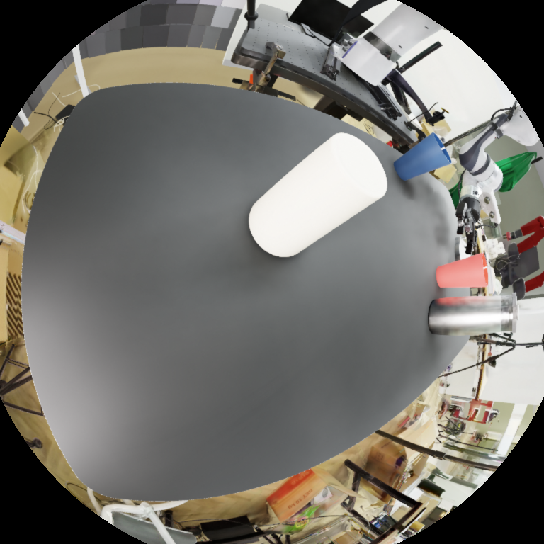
Input: Tell me whether the silver metal jug at pixel (456, 319) is closer to the camera than the surface at (188, 164). Answer yes or no.
Output: No.
Input: Camera-to-red cup at pixel (472, 270) range? Spell it out.
Output: Three hundred thirty-one millimetres.
Input: how much further back is the surface at (87, 216) compared to the surface at (76, 363)
Spell it out.
Output: Twenty-seven millimetres.
Input: quick q: the blue cup at pixel (421, 158) under 170 millimetres from the cam? Answer yes or no.
Output: No.
Input: If you stretched a string from the surface at (243, 142) straight to the blue cup at pixel (421, 158), how long would it be? Spell it out.
Output: Four hundred twelve millimetres.
Input: The white cup at pixel (300, 205) is it farther from camera than the surface at (142, 152)? Answer yes or no.
Output: No.
Input: What distance separates the white cup at pixel (300, 205) from the surface at (142, 152)? Spell it out.
Output: Two hundred twenty-six millimetres.
